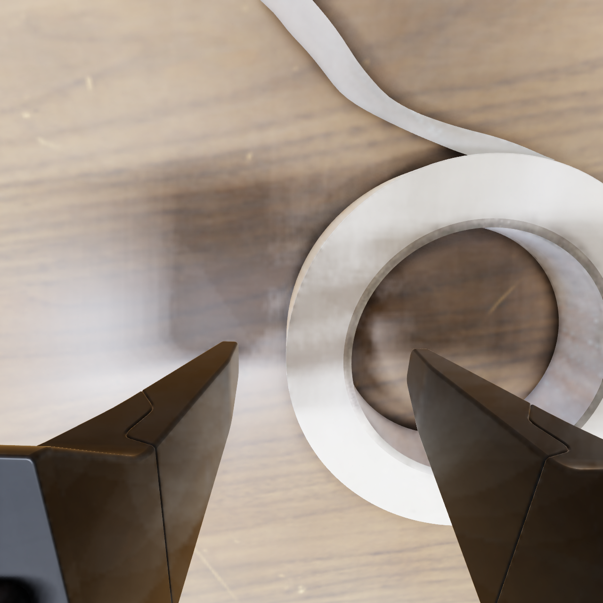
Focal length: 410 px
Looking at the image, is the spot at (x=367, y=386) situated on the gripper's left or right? right
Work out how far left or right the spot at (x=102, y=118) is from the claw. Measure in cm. left by 6.8
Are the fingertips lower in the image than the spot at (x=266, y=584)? no
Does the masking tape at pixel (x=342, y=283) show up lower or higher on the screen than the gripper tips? higher
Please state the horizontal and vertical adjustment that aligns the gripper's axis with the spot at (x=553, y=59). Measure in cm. right by 7.3 and up by 7.9
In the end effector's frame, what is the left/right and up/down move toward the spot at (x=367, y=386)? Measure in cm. right by 1.8 and down by 2.8
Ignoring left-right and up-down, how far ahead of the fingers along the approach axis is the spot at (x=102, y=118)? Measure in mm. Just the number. 46
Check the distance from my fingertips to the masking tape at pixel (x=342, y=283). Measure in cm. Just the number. 2.3
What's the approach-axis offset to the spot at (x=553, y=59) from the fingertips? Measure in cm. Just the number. 5.1
